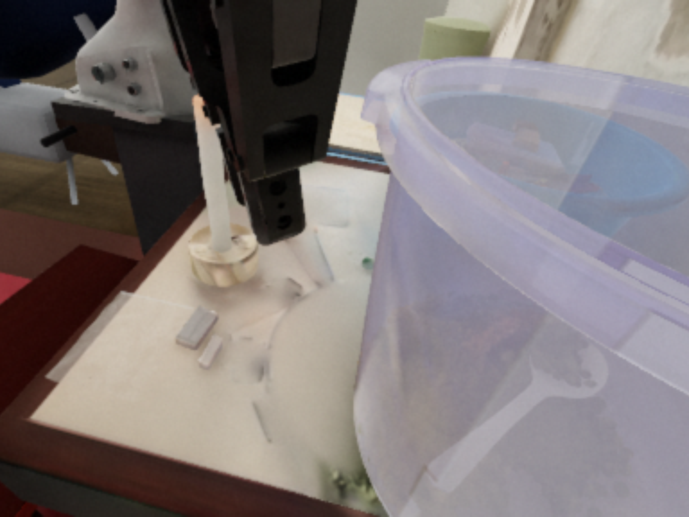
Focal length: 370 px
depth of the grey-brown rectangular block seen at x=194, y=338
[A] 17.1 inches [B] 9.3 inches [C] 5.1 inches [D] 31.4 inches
[B] 9.3 inches
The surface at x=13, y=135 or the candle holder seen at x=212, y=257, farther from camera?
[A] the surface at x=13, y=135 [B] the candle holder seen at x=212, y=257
[A] the surface at x=13, y=135
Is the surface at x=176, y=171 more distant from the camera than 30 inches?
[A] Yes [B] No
[B] No
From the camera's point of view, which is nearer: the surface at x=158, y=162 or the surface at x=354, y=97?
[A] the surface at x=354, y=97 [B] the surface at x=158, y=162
[B] the surface at x=158, y=162
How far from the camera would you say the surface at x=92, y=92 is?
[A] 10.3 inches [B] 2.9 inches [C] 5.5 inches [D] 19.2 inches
[D] 19.2 inches
